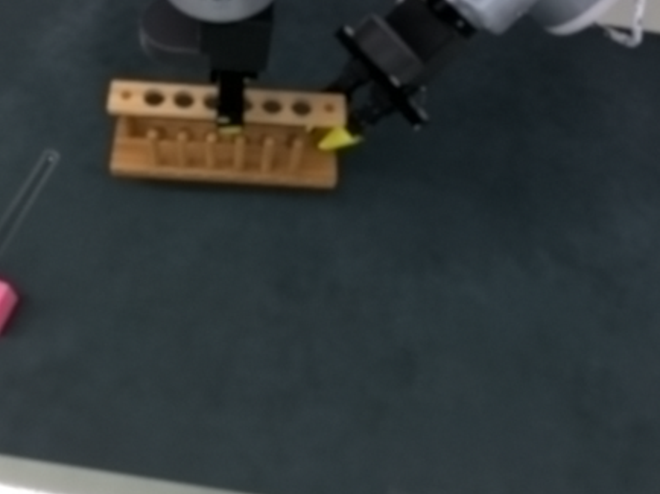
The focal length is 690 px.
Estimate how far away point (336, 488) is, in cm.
64.3
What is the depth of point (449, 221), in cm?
78.9
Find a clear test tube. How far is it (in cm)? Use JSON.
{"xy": [9, 225], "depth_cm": 71.9}
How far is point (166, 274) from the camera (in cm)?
73.5
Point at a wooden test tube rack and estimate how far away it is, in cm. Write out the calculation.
Location: (231, 157)
Edges: (117, 127), (322, 141)
Size in the image = √((322 − 117)² + (141 − 127)²) = 205 px
Physical size ≈ 22.6 cm
Distance from the camera = focal length × physical size / size in the image = 690 × 22.6 / 205 = 76.1 cm
